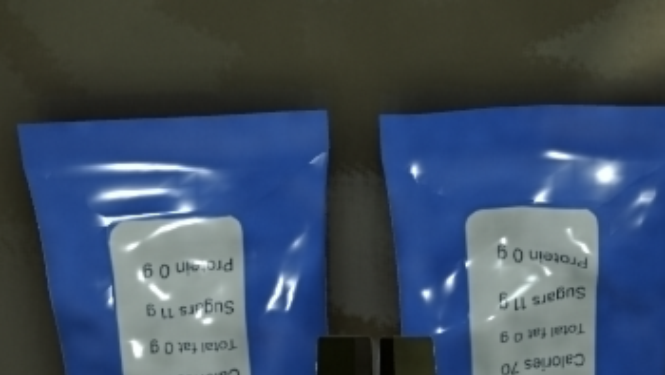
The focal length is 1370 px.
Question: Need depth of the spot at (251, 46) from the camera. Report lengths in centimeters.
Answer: 22.2 cm

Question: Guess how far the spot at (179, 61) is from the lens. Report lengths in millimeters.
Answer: 224 mm

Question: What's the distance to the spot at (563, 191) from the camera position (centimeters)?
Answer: 22.3 cm

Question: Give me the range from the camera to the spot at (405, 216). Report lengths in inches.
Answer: 8.9 in

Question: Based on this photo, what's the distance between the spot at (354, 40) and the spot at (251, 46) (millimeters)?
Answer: 17 mm

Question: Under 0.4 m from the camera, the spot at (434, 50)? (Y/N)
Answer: Y

